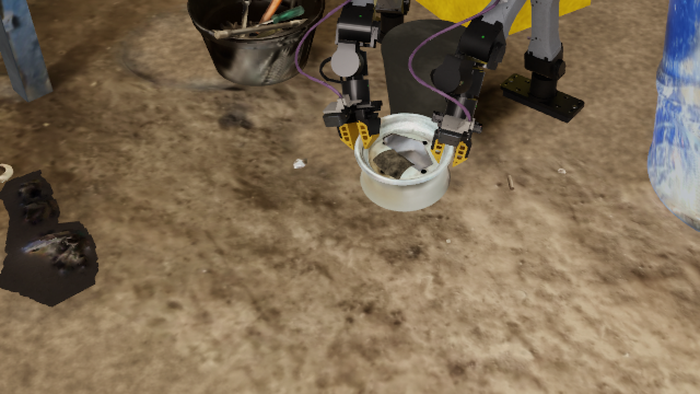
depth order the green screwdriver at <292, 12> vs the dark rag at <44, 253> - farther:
the green screwdriver
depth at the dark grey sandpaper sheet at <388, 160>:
1.81 meters
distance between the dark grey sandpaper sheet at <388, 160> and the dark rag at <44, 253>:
0.72 meters
